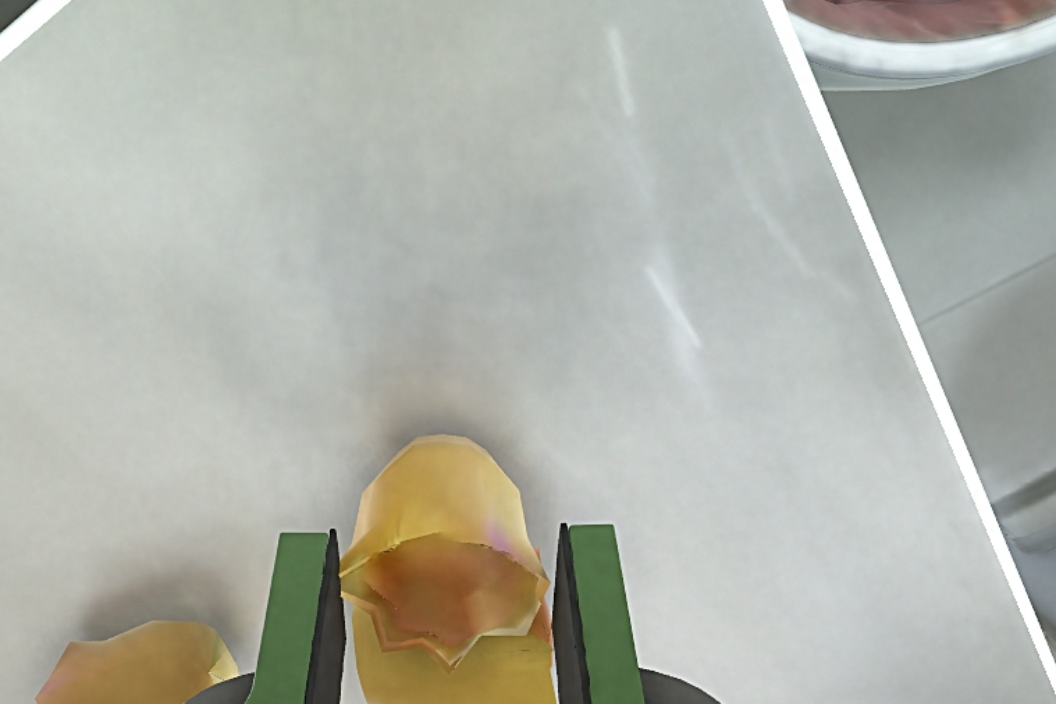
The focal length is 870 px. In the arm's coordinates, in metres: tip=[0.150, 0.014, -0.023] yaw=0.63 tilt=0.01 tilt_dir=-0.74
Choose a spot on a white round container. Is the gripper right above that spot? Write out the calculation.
White round container: at (1046, 39)
Going straight down, the gripper lands at: (442, 481)
Offset right in the image ≈ 0.244 m
Offset up in the image ≈ 0.052 m
Image right, in the arm's axes = (cos(yaw), sin(yaw)) = (cos(0.63), sin(0.63)) = (0.808, 0.589)
Image up, in the arm's axes = (-sin(yaw), cos(yaw)) = (-0.589, 0.808)
Move = offset right * image right + offset up * image up = 0.244 * (0.808, 0.589) + 0.052 * (-0.589, 0.808) = (0.167, 0.186) m
New position = tip + move = (0.150, 0.014) + (0.167, 0.186) = (0.317, 0.200) m
Distance to move = sqrt(0.167^2 + 0.186^2) = 0.250 m
Lined up (within 0.02 m)? 0.250 >= 0.02, so no
